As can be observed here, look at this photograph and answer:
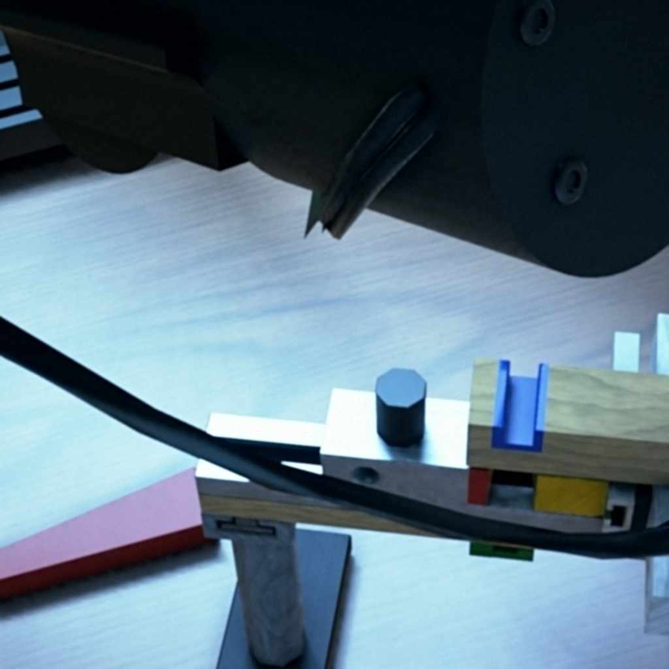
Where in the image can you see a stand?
[269, 632]

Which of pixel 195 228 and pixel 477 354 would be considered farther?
pixel 195 228

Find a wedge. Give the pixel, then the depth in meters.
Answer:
(53, 554), 0.594 meters

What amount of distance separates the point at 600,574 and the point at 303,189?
24.6 cm

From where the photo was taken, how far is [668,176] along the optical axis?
211 millimetres

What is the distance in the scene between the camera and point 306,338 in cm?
67.9

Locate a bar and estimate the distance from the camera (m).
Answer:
[607,438], 0.419 m

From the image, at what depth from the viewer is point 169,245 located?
71.9cm

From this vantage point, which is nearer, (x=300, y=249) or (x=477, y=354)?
(x=477, y=354)

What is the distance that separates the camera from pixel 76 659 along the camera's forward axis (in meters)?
0.581

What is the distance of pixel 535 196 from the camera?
194mm

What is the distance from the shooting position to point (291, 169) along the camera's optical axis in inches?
8.91

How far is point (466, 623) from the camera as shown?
58.5 cm

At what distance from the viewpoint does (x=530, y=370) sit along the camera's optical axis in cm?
66.3

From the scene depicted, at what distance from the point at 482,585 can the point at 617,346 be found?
0.160 metres

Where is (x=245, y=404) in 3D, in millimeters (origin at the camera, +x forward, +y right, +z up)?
(657, -38, -30)

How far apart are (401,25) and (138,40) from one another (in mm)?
51

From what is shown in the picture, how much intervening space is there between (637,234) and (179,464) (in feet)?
1.462

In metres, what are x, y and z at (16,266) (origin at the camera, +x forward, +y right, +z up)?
(0.714, -0.147, 0.031)

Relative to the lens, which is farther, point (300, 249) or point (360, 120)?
point (300, 249)
